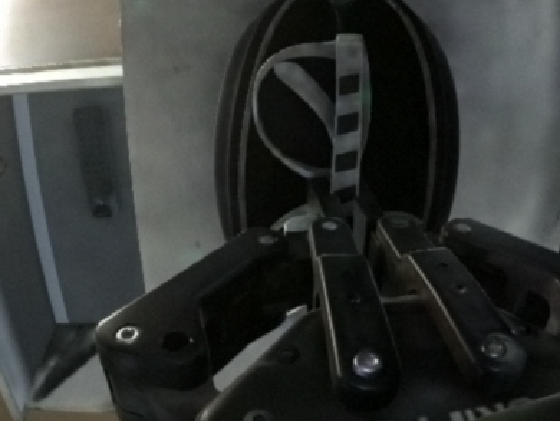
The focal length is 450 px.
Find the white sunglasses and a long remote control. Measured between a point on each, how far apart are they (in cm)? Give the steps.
White sunglasses: at (305, 96), depth ≈ 15.5 cm
Long remote control: at (89, 145), depth ≈ 67.9 cm
Offset in the image plane ≈ 25.5 cm
Depth offset = 67.9 - 15.5 = 52.4 cm
Distance = √(offset in the image plane² + depth offset²) = √(25.5² + 52.4²) = 58.3 cm
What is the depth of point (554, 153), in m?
0.258
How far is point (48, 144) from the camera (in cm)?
69.1
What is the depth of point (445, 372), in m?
0.071
